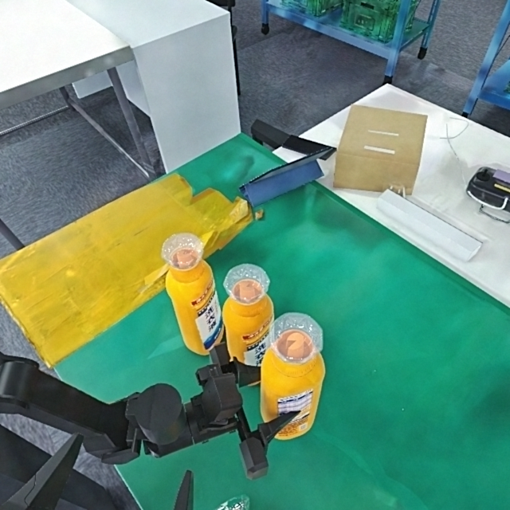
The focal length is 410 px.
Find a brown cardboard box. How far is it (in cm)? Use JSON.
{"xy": [388, 154], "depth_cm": 107.6}
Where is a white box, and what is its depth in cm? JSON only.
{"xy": [413, 212], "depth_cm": 104.8}
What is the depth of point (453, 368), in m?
0.817
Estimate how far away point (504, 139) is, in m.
1.287
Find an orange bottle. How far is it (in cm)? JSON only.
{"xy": [191, 293], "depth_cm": 67.5}
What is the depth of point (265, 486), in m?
0.697
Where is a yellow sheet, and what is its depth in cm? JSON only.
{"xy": [51, 296], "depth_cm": 94.9}
